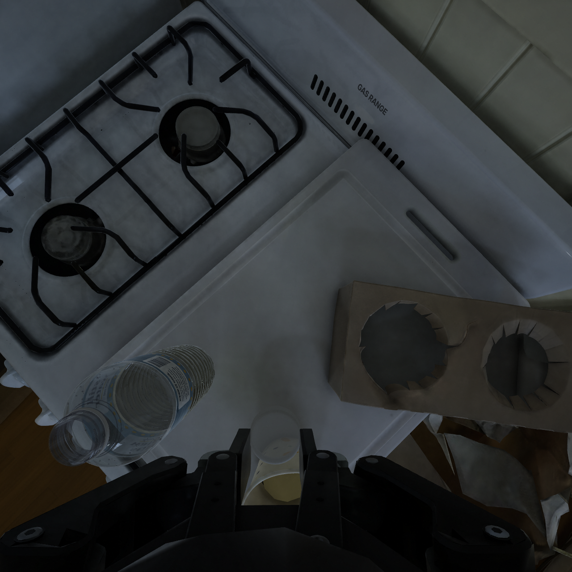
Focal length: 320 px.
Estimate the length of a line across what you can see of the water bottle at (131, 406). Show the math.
True size ≈ 6.1 cm
Edge pixels: (95, 370), (163, 438)
Size in pixels = √((163 − 95)² + (438 − 370)²) = 96 px
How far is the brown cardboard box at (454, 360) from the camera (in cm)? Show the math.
True size ≈ 10.8 cm
Edge pixels: (446, 416), (464, 297)
Size in pixels = √((464 − 446)² + (416 − 297)²) = 120 px
Depth = focal length × true size ÷ size in pixels = 320 × 10.8 ÷ 120 = 28.8 cm
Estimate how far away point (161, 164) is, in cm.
45.7
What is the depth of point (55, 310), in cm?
43.1
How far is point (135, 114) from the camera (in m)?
0.464
